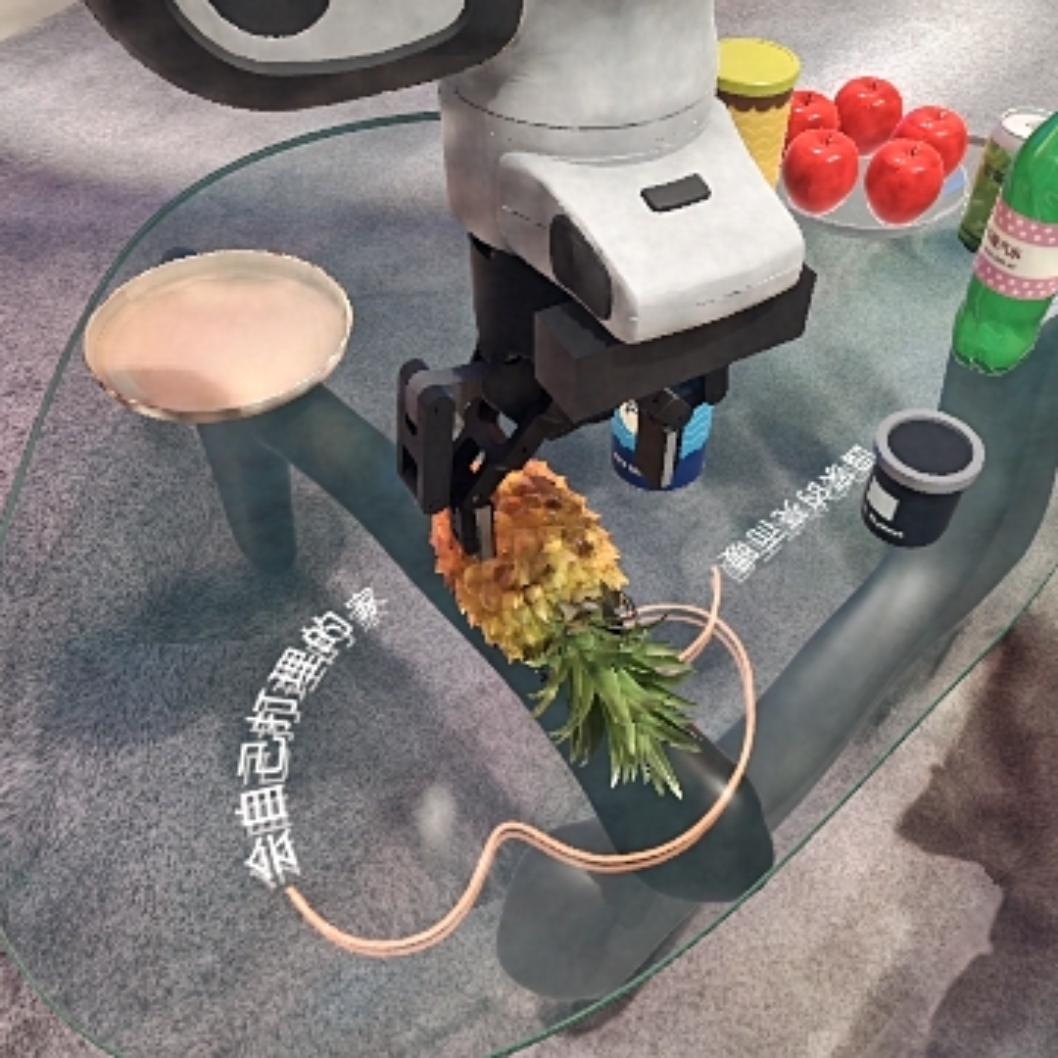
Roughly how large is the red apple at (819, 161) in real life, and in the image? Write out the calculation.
True size ≈ 7.3 cm
Edges: (819, 129), (819, 214)
Apparent size = 214 − 129 = 85 px
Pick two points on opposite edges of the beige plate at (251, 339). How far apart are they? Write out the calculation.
True size ≈ 19.7 cm
Edges: (82, 353), (352, 320)
Apparent size = √((352 − 82)² + (353 − 320)²) = 272 px
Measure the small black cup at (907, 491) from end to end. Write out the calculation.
True size ≈ 9.2 cm
Edges: (883, 540), (946, 414)
Apparent size = √((946 − 883)² + (540 − 414)²) = 141 px
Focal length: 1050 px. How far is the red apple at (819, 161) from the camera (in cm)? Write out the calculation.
Distance from the camera = focal length × true size / apparent size = 1050 × 7.3 / 85 = 90.2 cm
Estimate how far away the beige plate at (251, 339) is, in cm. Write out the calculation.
Distance from the camera = focal length × true size / apparent size = 1050 × 19.7 / 272 = 76.0 cm
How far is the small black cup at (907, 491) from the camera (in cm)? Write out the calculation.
Distance from the camera = focal length × true size / apparent size = 1050 × 9.2 / 141 = 68.5 cm
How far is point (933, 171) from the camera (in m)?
0.91
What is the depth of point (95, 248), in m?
1.56
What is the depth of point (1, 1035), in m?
0.84
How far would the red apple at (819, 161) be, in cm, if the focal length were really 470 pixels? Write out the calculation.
Distance from the camera = focal length × true size / apparent size = 470 × 7.3 / 85 = 40.4 cm
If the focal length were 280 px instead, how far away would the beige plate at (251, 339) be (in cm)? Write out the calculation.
Distance from the camera = focal length × true size / apparent size = 280 × 19.7 / 272 = 20.3 cm
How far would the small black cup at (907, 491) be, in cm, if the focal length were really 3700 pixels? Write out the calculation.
Distance from the camera = focal length × true size / apparent size = 3700 × 9.2 / 141 = 241.4 cm
